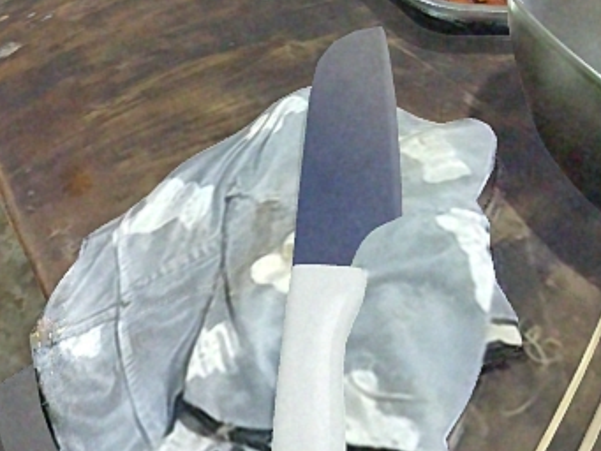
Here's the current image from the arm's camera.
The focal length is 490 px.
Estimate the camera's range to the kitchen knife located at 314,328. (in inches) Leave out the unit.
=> 6.1
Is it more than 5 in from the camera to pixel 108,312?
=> yes
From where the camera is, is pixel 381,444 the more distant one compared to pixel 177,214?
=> no
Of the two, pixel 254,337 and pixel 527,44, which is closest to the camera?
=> pixel 254,337
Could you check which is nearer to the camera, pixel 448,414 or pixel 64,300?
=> pixel 448,414
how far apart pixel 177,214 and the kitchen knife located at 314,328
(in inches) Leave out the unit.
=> 3.6
